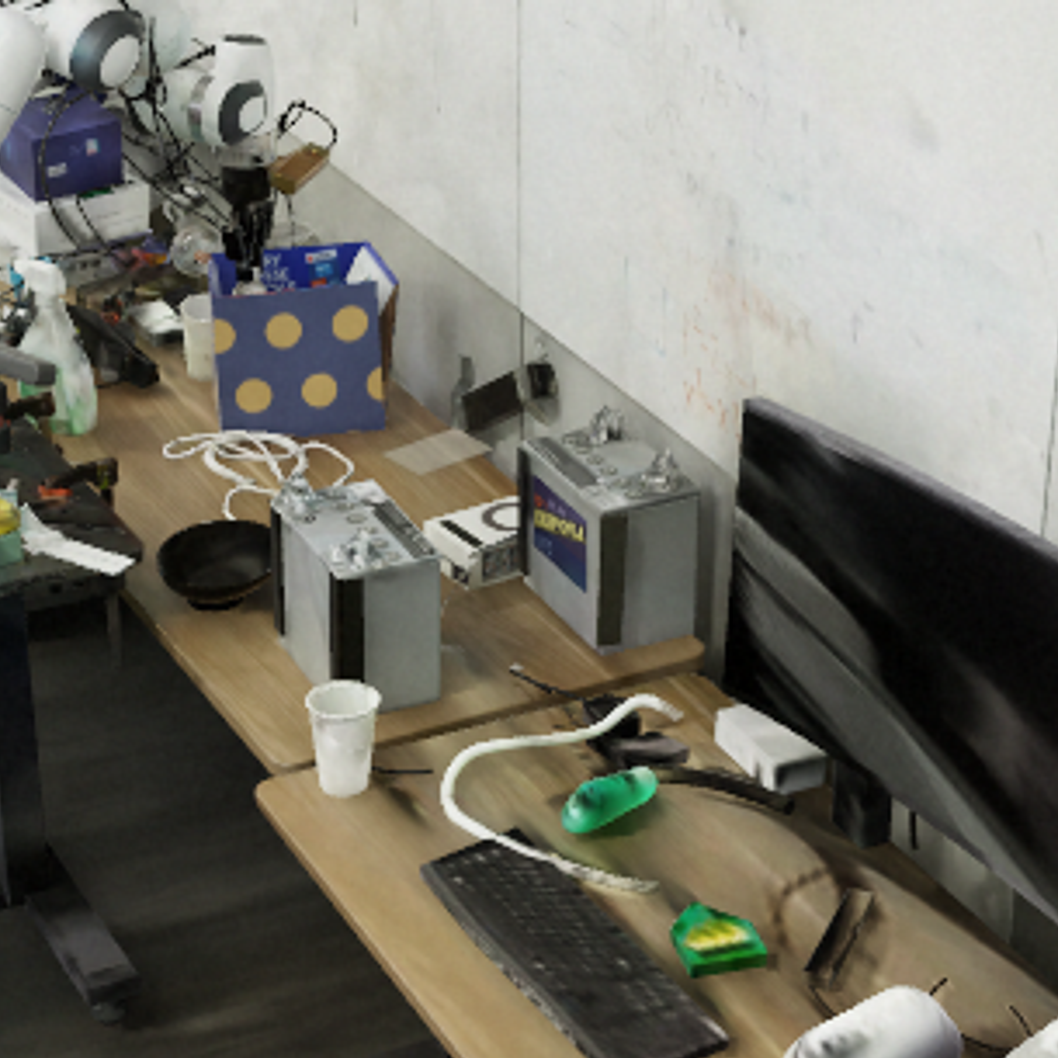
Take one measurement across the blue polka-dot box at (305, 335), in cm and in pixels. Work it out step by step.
Physical size ≈ 28.5 cm
Opposite edges: (301, 246), (310, 436)
Apparent size = √((310 − 301)² + (436 − 246)²) = 190 px
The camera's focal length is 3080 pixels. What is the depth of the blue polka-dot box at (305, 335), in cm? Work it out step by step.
Depth = focal length × physical size / apparent size = 3080 × 28.5 / 190 = 462.0 cm
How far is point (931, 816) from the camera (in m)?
3.312
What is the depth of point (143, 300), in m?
4.962
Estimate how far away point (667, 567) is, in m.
3.869
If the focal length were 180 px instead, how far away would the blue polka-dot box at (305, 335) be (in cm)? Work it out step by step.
Depth = focal length × physical size / apparent size = 180 × 28.5 / 190 = 27.0 cm
